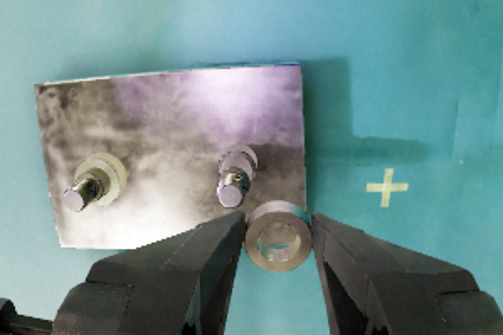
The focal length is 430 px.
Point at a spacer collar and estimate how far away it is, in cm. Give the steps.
Location: (276, 211)
Edge pixels: (278, 200), (278, 272)
Size in pixels = 272 - 200 = 72 px
Real size ~ 2.7 cm
Distance from the camera = focal length * real size / size in pixels = 430 * 2.7 / 72 = 16.1 cm
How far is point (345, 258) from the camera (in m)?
0.11
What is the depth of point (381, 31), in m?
0.24
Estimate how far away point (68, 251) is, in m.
0.27
